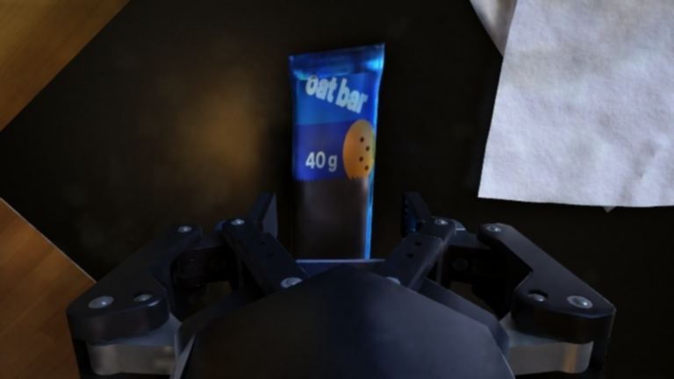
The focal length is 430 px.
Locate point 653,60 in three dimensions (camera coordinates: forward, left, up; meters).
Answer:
(0.205, -0.152, 0.062)

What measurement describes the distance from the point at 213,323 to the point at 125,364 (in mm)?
47

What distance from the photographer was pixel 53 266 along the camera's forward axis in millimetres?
1072

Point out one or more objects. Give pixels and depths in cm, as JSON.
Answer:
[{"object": "snack bar", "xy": [333, 82], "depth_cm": 20.2}]

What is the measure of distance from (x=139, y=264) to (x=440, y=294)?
0.090m

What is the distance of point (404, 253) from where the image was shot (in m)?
0.128

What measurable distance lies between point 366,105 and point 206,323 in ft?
0.474

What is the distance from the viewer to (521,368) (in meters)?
0.110

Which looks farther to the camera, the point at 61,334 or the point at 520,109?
the point at 61,334

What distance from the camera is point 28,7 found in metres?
0.883

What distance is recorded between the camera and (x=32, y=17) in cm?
88.9

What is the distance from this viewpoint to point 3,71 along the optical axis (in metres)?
0.923

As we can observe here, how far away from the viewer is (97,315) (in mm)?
106

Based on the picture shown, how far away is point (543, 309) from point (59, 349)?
137.8cm

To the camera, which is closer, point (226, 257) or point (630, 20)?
point (226, 257)

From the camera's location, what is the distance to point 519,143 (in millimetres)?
217

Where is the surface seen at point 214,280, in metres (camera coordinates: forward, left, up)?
(0.159, 0.046, -0.034)

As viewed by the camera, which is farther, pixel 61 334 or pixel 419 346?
pixel 61 334
